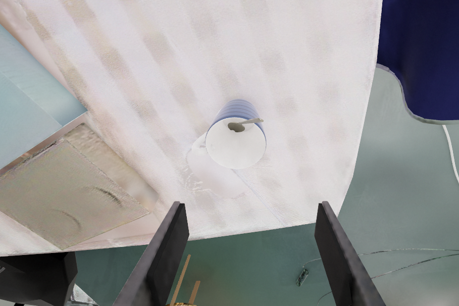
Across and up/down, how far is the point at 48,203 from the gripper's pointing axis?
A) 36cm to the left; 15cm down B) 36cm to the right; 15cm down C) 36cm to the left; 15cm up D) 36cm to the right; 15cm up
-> A
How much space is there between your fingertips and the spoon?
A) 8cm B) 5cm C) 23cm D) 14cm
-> C
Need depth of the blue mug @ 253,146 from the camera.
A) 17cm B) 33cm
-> B
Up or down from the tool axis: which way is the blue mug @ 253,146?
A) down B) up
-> A
